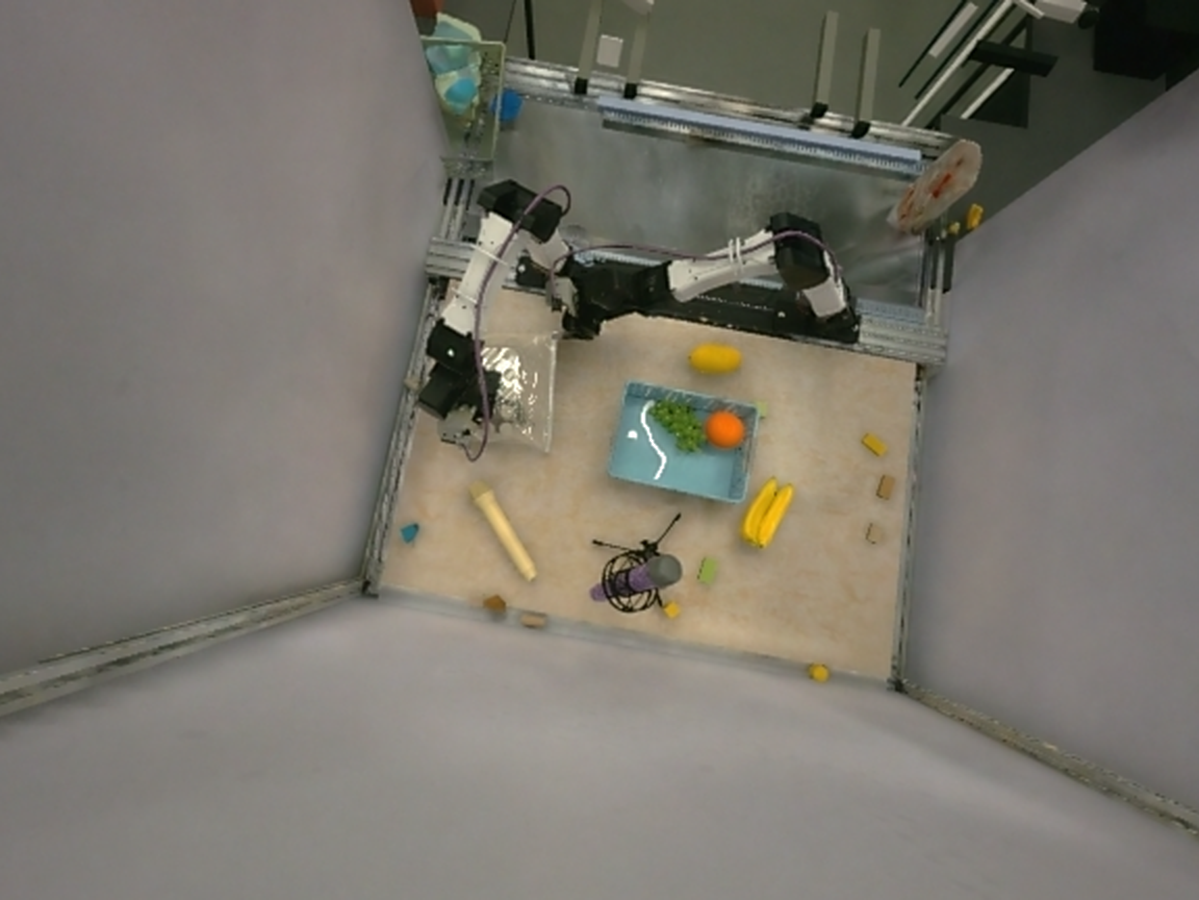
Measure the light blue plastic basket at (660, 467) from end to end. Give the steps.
Physical size: about 30.8 cm
Edge pixels: (614, 426), (755, 456)
Size in the image = sqrt((755 - 614)^2 + (456 - 426)^2) = 144 px
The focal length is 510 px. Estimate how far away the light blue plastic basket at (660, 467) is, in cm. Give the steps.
Distance from the camera = focal length * physical size / size in the image = 510 * 30.8 / 144 = 109.1 cm
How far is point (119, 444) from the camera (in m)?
0.49
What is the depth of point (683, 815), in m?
0.45
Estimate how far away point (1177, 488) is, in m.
0.70
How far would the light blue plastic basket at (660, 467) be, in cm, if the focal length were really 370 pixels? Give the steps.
Distance from the camera = focal length * physical size / size in the image = 370 * 30.8 / 144 = 79.1 cm
